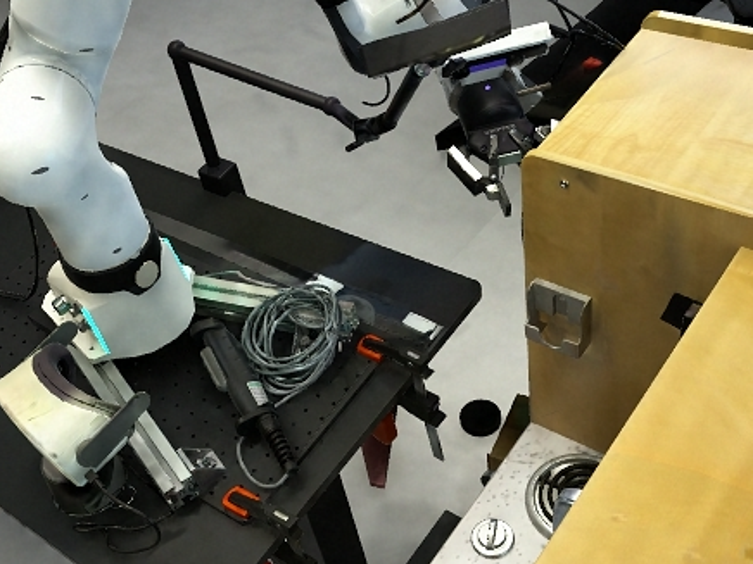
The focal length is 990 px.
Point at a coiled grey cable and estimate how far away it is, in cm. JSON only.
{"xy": [334, 309], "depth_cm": 121.3}
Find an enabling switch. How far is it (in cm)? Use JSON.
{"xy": [235, 380], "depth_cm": 121.3}
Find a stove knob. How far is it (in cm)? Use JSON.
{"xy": [498, 538], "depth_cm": 120.9}
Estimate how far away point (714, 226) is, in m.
0.908
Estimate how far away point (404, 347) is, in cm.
120.5
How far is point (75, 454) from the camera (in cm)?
107.1
